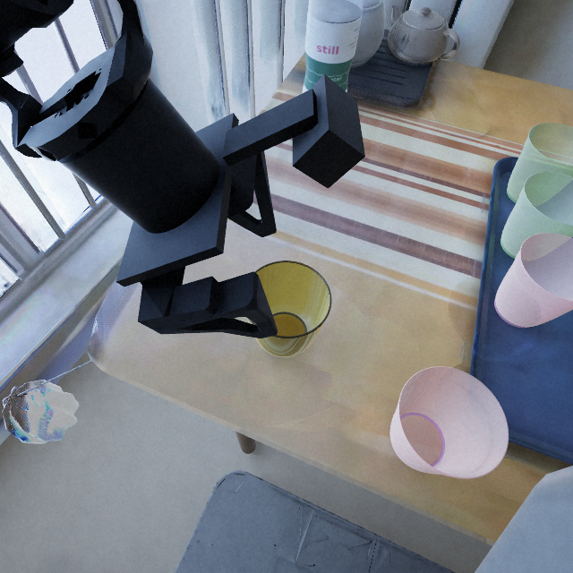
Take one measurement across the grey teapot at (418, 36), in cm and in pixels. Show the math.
Real span ≈ 10.9 cm
Edge pixels: (389, 30), (459, 46)
Span in pixels = √((459 − 389)² + (46 − 30)²) = 72 px
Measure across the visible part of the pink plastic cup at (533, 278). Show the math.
Real span ≈ 8.5 cm
Edge pixels: (533, 234), (533, 325)
Span in pixels = 325 − 234 = 91 px
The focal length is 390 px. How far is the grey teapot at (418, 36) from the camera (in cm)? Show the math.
Distance from the camera = focal length × real span / span in pixels = 390 × 10.9 / 72 = 59.0 cm
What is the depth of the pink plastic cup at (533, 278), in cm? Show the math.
Distance from the camera = focal length × real span / span in pixels = 390 × 8.5 / 91 = 36.4 cm
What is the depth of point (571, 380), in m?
0.355
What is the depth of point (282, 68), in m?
0.840
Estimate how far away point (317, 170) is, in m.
0.177
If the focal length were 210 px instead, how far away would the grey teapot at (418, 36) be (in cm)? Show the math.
Distance from the camera = focal length × real span / span in pixels = 210 × 10.9 / 72 = 31.8 cm
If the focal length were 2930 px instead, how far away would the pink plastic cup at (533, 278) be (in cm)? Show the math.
Distance from the camera = focal length × real span / span in pixels = 2930 × 8.5 / 91 = 273.7 cm
